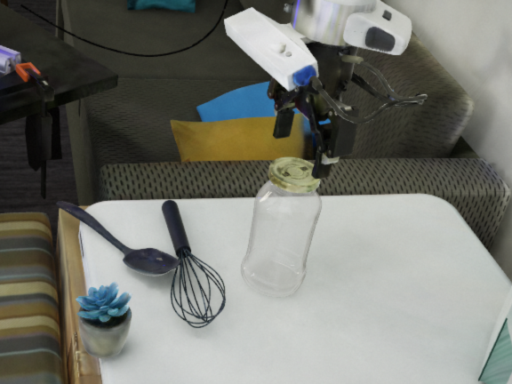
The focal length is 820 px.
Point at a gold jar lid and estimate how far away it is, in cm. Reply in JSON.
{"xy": [300, 180], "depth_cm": 100.1}
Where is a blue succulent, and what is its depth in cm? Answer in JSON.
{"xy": [112, 314], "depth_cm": 91.1}
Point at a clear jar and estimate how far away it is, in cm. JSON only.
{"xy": [270, 265], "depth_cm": 105.2}
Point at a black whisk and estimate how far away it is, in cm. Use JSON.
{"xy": [180, 240], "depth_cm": 110.8}
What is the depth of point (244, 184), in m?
1.39
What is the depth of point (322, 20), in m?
0.85
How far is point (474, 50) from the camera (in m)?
1.65
